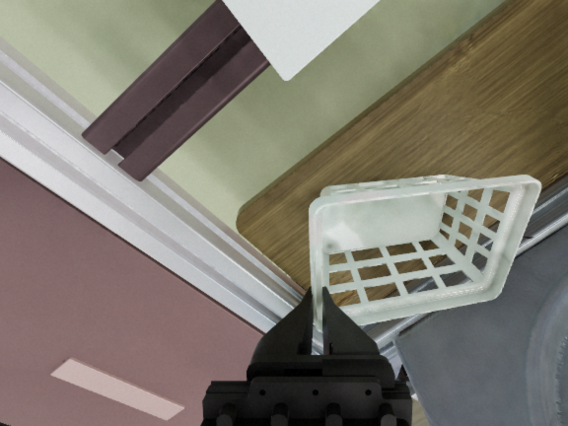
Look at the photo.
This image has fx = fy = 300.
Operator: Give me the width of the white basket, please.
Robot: I'd put it at 0.101 m.
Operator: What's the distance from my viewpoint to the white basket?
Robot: Maybe 0.243 m.
